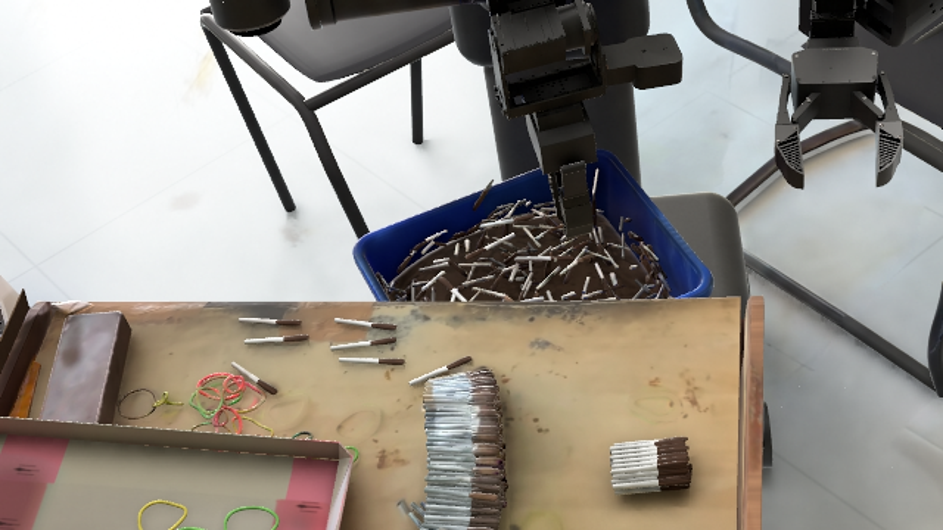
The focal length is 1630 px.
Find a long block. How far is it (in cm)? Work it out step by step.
Location: (97, 337)
Opposite edges: (54, 360), (123, 374)
Span in the image = √((123 - 54)² + (374 - 360)²) = 70 px
Actual span ≈ 6.9 cm
Depth = focal length × actual span / span in the image = 1630 × 6.9 / 70 = 160.7 cm
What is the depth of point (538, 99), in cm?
152.0
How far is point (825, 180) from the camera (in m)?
2.95
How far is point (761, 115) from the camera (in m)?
3.12
